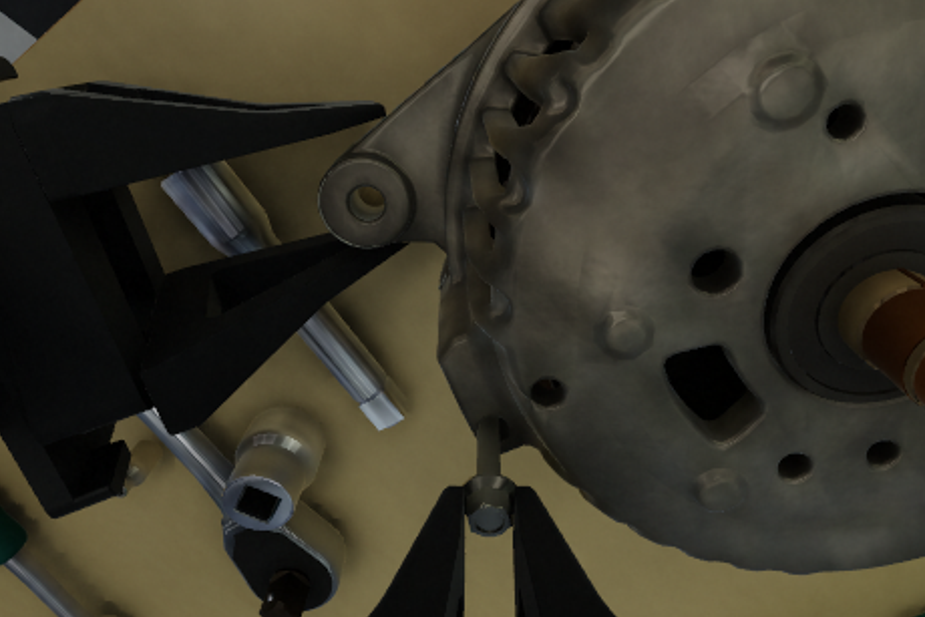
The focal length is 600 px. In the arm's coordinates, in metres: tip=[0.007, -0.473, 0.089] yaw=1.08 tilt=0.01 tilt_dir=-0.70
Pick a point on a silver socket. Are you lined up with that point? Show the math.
Silver socket: at (258, 481)
Where the gripper would land: (488, 447)
Gap right in the image: about -0.083 m
Gap up in the image: about -0.078 m
Image right, in the arm's axes = (cos(yaw), sin(yaw)) = (cos(1.08), sin(1.08)) = (0.471, 0.882)
Image up, in the arm's axes = (-sin(yaw), cos(yaw)) = (-0.882, 0.471)
Move = gap right * image right + gap up * image up = -0.083 * (0.471, 0.882) + (-0.078) * (-0.882, 0.471) = (0.030, -0.110) m
Target = tip + move = (0.007, -0.473) + (0.030, -0.110) = (0.037, -0.583) m
Distance to move = sqrt(0.030^2 + (-0.110)^2) = 0.114 m
Lined up (within 0.02 m)? 0.114 >= 0.02, so no
